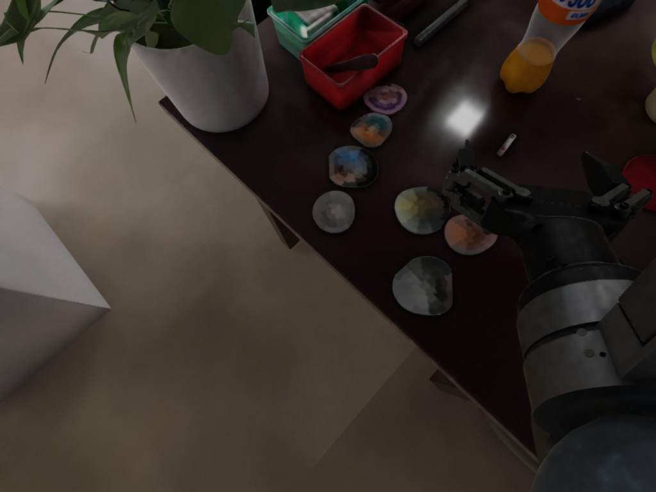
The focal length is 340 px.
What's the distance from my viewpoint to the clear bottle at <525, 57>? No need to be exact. The picture puts the clear bottle at <525, 57> at a depth of 0.48 m.
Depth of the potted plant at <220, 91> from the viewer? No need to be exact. Relative to the camera, the potted plant at <220, 91> sits at a depth of 0.46 m.
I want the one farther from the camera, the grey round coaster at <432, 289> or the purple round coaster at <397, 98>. Comparing the purple round coaster at <397, 98> and the grey round coaster at <432, 289>, the more distant object is the purple round coaster.
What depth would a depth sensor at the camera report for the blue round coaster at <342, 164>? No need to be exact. Looking through the camera, the blue round coaster at <342, 164> is about 0.51 m away.
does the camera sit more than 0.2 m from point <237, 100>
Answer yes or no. yes
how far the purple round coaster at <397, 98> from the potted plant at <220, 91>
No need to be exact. The vector from the purple round coaster at <397, 98> to the potted plant at <220, 91> has a length of 0.27 m.
